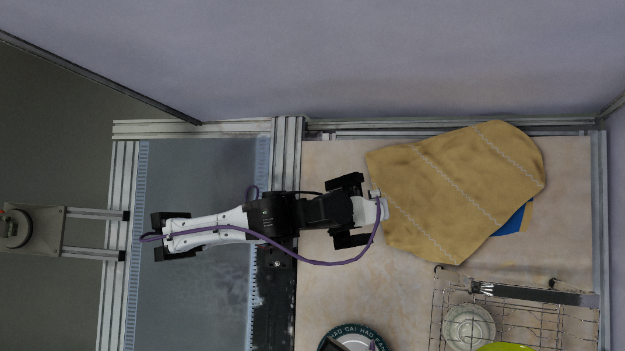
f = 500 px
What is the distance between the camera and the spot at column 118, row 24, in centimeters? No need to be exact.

80 cm

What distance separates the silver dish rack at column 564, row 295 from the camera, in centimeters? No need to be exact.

78 cm

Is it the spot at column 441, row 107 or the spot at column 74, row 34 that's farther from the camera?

the spot at column 441, row 107

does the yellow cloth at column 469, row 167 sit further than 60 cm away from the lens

yes

